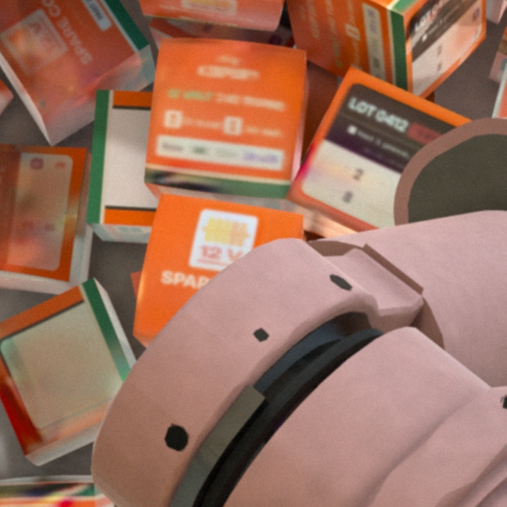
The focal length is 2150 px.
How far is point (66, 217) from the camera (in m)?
0.760
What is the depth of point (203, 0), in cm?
72.4
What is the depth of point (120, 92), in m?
0.763
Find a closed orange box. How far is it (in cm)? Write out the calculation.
Pixel: (58, 338)
Edge pixels: (0, 400), (129, 343)
Span in pixels = sqrt((129 - 0)**2 + (400 - 343)**2) = 141 px
Actual span ~ 5.2 cm
Depth = focal length * actual span / span in pixels = 2150 * 5.2 / 141 = 79.3 cm
